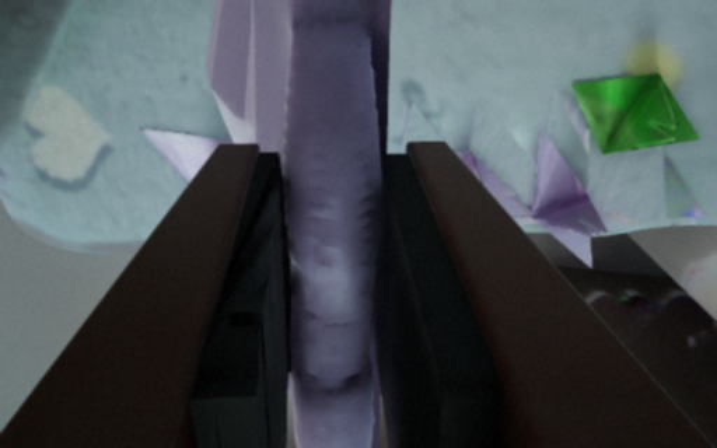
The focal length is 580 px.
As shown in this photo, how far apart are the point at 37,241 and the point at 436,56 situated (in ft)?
2.809

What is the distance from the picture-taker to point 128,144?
0.429 metres

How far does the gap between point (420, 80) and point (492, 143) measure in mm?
76

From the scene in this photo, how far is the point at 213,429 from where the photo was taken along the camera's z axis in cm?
2.9

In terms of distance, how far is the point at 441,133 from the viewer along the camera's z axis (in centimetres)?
44.0

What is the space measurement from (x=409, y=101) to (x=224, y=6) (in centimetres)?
28.6

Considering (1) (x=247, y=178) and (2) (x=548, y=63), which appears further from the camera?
(2) (x=548, y=63)

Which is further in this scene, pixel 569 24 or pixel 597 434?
pixel 569 24

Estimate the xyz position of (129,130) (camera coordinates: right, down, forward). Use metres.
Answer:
(-0.168, -0.068, 0.424)

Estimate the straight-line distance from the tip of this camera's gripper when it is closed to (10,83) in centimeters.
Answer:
42.7

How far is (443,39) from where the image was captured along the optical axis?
0.409m

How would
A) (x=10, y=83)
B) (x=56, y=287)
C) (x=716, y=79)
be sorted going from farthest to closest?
(x=56, y=287), (x=716, y=79), (x=10, y=83)

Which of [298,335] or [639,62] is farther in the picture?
[639,62]

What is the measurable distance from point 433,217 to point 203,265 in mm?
18

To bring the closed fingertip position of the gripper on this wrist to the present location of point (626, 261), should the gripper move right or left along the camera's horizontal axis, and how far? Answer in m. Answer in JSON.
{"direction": "right", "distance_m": 0.505}

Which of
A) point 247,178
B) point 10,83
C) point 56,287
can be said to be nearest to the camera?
point 247,178

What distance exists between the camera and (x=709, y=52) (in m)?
0.424

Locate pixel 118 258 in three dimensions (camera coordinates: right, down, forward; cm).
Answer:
(-42.3, 6.0, 102.1)

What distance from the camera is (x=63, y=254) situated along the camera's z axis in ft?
3.317

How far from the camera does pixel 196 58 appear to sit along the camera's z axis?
15.91 inches

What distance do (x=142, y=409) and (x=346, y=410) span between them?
3.8 centimetres

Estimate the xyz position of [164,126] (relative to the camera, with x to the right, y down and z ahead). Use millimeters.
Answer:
(-142, -71, 425)

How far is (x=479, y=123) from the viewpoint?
17.24 inches

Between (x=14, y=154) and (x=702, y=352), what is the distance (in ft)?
3.053

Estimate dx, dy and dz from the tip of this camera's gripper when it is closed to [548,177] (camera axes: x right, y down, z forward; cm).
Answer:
(15.3, -4.1, 39.2)

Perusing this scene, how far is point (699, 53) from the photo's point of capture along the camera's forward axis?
424 mm

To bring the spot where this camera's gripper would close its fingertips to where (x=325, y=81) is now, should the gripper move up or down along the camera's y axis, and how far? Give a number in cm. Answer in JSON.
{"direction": "up", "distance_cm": 1.6}
